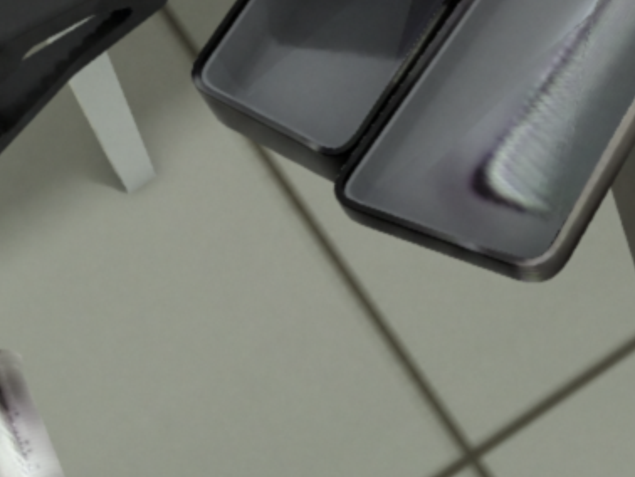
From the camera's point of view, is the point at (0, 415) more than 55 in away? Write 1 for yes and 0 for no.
0

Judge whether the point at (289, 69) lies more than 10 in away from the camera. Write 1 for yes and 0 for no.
1

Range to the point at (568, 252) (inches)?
23.1

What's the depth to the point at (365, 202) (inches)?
24.2

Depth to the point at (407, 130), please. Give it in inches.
24.4

